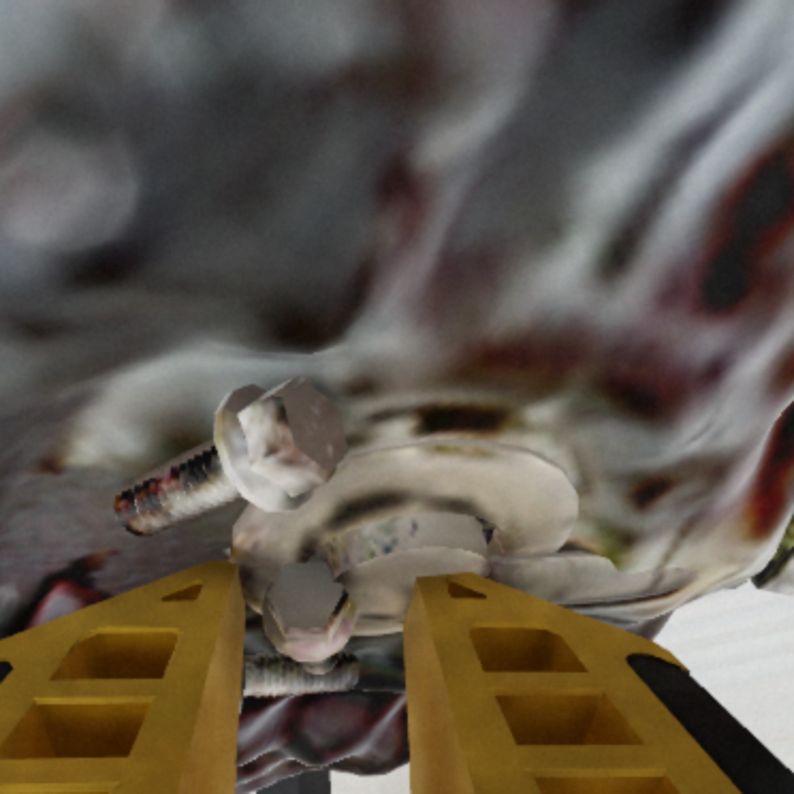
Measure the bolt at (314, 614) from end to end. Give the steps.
Physical size ≈ 1.3 cm
Edge pixels: (271, 583), (347, 638)
Apparent size = sqrt((347 - 271)^2 + (638 - 583)^2) = 94 px
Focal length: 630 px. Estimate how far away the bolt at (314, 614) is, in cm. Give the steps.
Distance from the camera = focal length * physical size / apparent size = 630 * 1.3 / 94 = 8.7 cm
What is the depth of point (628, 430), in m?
0.076
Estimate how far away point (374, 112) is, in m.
0.048
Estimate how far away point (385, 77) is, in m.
0.047
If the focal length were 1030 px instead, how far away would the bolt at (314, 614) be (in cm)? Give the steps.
Distance from the camera = focal length * physical size / apparent size = 1030 * 1.3 / 94 = 14.2 cm
